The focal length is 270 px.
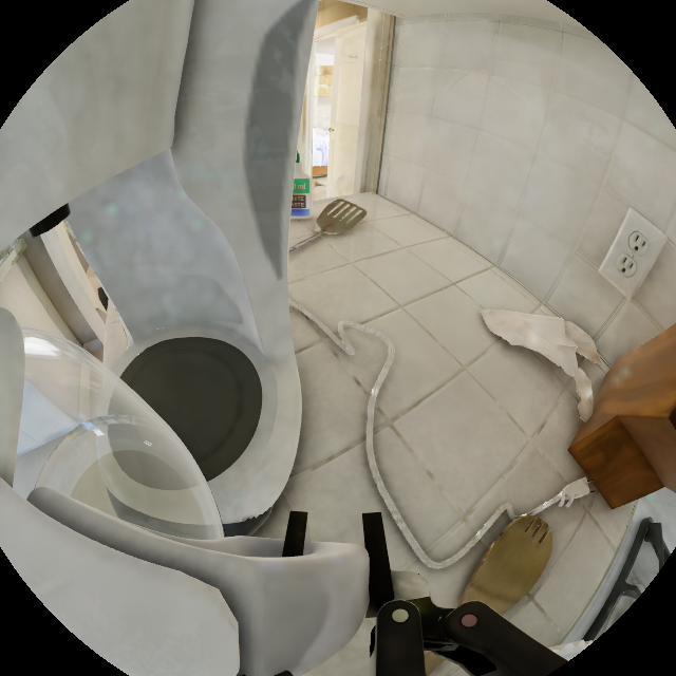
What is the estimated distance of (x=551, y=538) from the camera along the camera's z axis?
139 mm

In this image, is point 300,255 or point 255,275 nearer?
point 255,275

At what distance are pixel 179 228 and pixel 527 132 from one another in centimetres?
47.5

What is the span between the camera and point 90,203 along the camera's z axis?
0.104 meters

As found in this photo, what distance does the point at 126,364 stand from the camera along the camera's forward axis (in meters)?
0.196

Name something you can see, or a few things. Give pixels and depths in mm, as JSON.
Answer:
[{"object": "wooden utensil", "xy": [520, 561], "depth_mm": 136}, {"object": "slotted turner", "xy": [337, 226], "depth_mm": 466}, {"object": "white power cord", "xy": [579, 491], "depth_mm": 160}, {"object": "crumpled off-white sheet", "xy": [551, 335], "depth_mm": 283}]

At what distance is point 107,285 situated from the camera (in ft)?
0.519

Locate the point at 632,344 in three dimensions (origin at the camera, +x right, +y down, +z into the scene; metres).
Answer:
(0.442, 0.010, 0.240)

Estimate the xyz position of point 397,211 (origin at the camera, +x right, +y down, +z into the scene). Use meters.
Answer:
(0.132, -0.280, 0.554)

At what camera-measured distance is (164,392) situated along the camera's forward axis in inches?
7.29

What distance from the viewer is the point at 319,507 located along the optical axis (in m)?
0.183

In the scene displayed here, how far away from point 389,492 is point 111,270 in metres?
0.280

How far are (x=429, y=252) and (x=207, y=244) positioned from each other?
37.9cm

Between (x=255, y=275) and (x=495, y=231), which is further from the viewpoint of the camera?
(x=495, y=231)

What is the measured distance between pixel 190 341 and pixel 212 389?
5.9cm

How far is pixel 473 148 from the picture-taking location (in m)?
0.357

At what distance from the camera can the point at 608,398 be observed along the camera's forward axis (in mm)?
192

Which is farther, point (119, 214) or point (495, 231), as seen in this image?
point (495, 231)
